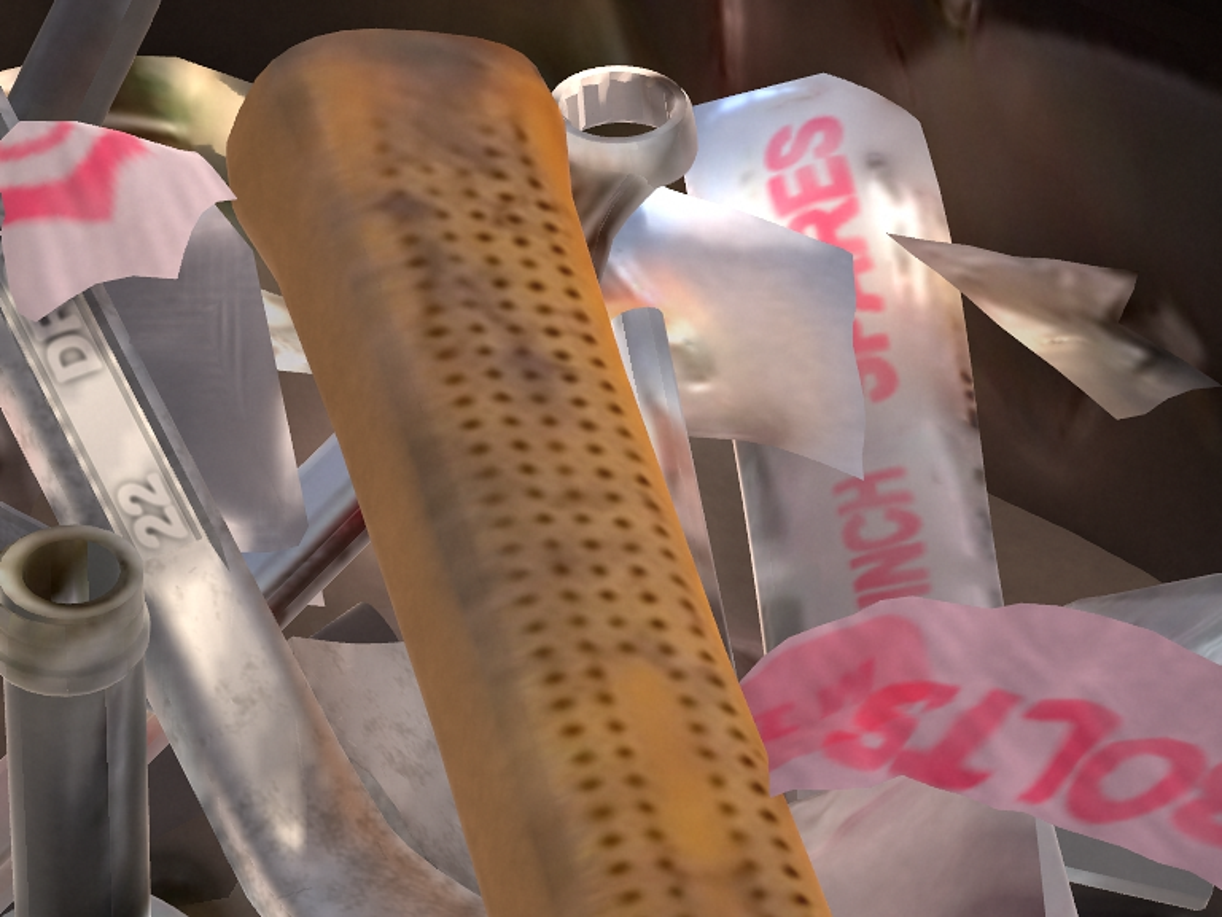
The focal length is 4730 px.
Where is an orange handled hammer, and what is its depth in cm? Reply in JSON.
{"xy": [661, 768], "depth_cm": 48.9}
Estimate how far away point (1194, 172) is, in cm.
60.4
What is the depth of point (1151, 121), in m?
0.605
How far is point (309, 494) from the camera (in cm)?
57.4
